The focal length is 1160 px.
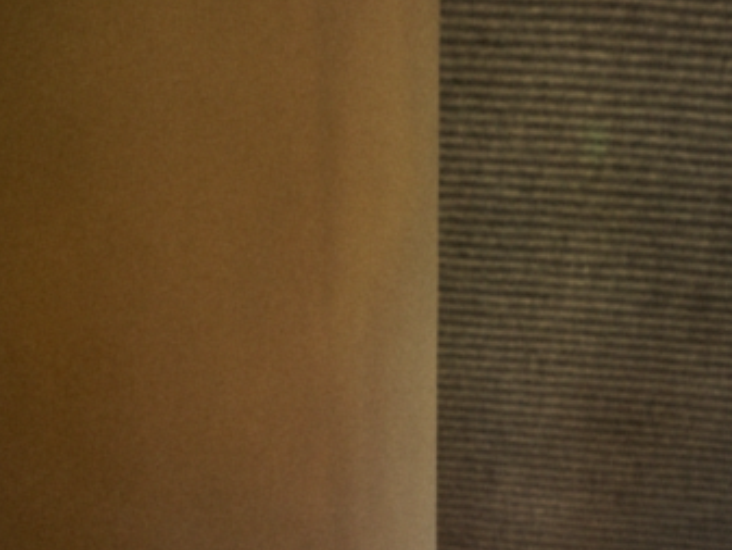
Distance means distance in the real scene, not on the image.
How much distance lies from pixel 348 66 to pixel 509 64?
1.292 ft

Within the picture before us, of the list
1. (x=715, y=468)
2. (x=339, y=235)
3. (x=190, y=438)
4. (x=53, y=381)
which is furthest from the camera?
(x=715, y=468)

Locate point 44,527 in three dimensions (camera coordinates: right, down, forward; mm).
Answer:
(-19, 15, 71)

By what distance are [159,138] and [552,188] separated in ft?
1.585

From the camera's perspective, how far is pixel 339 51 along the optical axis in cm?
14.7

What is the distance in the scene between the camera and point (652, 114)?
532 millimetres

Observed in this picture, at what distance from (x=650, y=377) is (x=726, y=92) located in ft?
0.504

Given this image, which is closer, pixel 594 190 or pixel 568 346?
pixel 594 190

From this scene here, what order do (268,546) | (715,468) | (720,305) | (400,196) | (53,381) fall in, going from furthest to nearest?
(715,468)
(720,305)
(400,196)
(268,546)
(53,381)

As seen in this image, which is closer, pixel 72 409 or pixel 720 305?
pixel 72 409

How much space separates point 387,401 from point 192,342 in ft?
0.368

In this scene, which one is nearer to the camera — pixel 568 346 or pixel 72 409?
pixel 72 409

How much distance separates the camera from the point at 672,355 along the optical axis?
0.583m

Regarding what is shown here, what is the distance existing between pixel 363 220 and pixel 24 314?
0.350 ft

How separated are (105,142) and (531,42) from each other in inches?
18.56

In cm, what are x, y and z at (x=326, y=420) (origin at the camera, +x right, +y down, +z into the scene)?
(-0.5, 1.9, 15.4)

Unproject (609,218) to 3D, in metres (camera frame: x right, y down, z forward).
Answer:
(0.118, -0.027, 0.558)

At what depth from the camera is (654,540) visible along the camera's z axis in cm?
63.3

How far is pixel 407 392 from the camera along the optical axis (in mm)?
231

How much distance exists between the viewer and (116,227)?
79 millimetres

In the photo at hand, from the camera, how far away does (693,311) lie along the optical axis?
57.1 cm

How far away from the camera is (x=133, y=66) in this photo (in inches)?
3.16

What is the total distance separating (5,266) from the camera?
64mm
